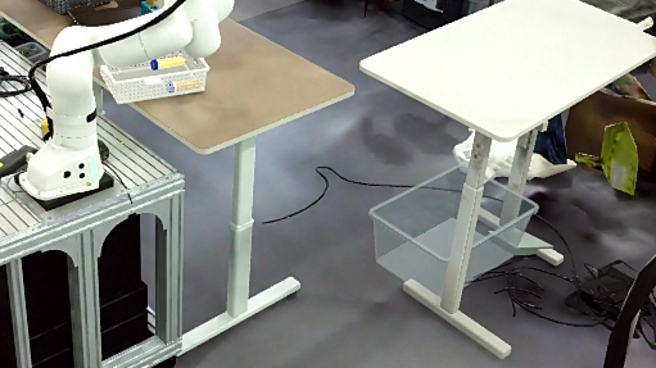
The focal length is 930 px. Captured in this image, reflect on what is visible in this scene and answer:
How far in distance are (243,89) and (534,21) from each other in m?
1.159

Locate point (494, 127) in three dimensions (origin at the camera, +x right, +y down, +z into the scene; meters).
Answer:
(0.470, -0.160, 2.674)

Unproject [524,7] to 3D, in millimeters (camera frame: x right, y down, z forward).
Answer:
(707, -640, 3408)

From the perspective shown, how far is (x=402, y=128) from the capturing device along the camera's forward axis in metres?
4.423

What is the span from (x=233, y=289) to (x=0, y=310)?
789mm

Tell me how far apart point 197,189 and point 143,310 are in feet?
3.501

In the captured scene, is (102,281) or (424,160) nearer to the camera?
(102,281)

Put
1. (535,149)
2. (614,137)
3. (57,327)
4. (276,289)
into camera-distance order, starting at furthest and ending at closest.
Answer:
(535,149) → (614,137) → (276,289) → (57,327)

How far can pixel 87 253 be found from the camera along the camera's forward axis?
2460mm

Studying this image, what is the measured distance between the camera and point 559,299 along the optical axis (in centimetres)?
348.7

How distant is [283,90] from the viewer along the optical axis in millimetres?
2769

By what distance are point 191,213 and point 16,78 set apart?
101.8 cm

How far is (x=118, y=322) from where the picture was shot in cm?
280.3

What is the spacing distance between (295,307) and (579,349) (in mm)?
981

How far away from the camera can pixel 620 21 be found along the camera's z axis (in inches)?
133.28

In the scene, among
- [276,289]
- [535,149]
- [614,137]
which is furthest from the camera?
[535,149]

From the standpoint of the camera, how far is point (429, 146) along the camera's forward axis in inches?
169.62

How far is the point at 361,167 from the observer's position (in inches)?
161.88

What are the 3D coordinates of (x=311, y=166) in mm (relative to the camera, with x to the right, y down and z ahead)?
(-73, -79, 4084)

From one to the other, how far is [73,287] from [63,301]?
11.6 centimetres

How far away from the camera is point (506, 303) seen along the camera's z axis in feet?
11.287

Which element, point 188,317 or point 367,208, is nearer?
point 188,317

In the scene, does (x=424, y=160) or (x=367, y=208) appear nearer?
(x=367, y=208)
